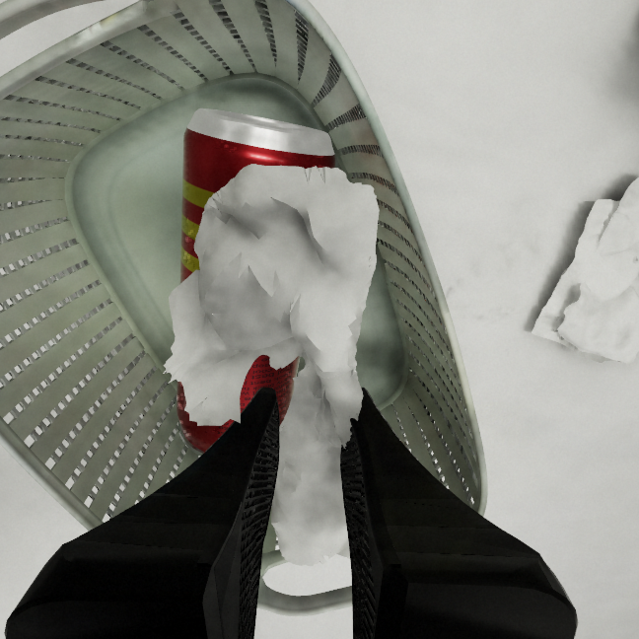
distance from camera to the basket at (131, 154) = 8 inches
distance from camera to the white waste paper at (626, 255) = 8 inches
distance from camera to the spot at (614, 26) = 7 inches
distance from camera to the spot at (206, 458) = 3 inches
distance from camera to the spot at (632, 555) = 13 inches
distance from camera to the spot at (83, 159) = 7 inches
